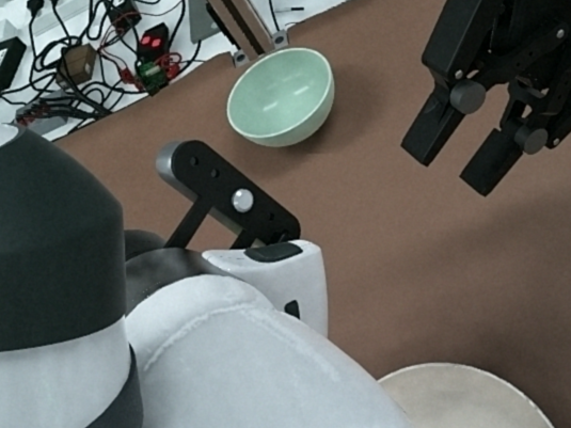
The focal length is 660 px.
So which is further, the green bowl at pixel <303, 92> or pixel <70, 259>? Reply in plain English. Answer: Of the two, the green bowl at pixel <303, 92> and pixel <70, 259>, the farther is the green bowl at pixel <303, 92>.
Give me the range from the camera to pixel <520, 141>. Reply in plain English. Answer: Pixel <520, 141> appears at a camera distance of 38.5 cm.
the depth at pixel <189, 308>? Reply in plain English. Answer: The image puts pixel <189, 308> at a depth of 26.9 cm.
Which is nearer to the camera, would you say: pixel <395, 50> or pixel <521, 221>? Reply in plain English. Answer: Of pixel <395, 50> and pixel <521, 221>, the camera is closer to pixel <521, 221>.
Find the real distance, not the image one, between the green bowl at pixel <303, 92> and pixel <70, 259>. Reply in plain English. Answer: Between the green bowl at pixel <303, 92> and pixel <70, 259>, the distance is 66.7 cm.
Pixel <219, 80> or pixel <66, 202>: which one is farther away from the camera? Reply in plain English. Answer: Out of pixel <219, 80> and pixel <66, 202>, the one further from the camera is pixel <219, 80>.
